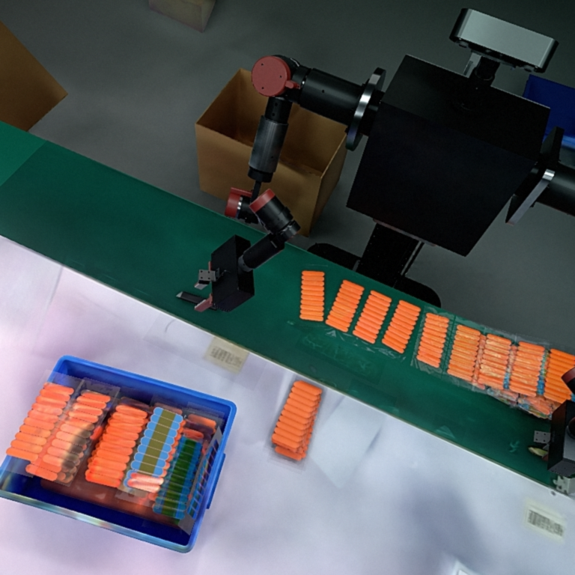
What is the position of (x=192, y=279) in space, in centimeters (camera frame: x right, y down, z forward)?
(-25.7, -2.1, 136.6)

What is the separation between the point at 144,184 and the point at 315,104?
688mm

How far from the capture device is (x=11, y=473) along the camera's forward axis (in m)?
0.987

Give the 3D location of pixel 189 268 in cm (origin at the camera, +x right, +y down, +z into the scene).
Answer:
(-26.8, -5.2, 138.2)

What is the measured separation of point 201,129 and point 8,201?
89.4 cm

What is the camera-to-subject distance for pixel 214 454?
3.539 feet

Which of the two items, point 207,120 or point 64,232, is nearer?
point 64,232

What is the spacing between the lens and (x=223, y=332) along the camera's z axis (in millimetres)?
1299

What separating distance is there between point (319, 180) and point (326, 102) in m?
1.026

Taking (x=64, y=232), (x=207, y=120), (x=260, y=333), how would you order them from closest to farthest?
(x=260, y=333), (x=64, y=232), (x=207, y=120)

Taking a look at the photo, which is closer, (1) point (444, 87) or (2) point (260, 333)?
(1) point (444, 87)

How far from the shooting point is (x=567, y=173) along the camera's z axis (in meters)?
0.949

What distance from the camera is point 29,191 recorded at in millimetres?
1450

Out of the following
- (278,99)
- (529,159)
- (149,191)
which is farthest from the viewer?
(149,191)

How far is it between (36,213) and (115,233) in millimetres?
231

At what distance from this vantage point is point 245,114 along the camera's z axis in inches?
98.13

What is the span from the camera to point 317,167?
2.569 m

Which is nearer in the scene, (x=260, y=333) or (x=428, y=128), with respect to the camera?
(x=428, y=128)

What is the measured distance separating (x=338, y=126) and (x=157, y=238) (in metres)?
1.216

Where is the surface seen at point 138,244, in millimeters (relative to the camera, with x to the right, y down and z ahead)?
(-413, -119, 1402)

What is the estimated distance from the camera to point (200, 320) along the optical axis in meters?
1.308

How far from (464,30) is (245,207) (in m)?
0.616

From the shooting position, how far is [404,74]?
0.956m
